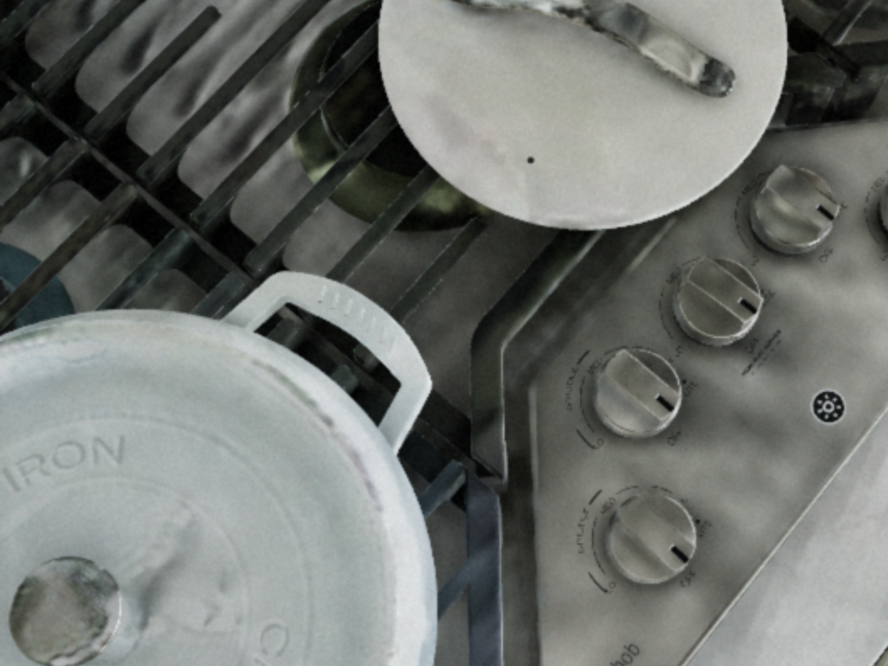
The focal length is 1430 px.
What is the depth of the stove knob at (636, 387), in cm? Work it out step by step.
True span ≈ 4.4 cm
Edge pixels: (636, 348), (636, 438)
Span in the image = 438 − 348 = 90 px
Depth = focal length × true span / span in the image = 1430 × 4.4 / 90 = 69.9 cm
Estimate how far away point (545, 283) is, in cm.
68.6
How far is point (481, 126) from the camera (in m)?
0.691
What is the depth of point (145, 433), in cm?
53.9
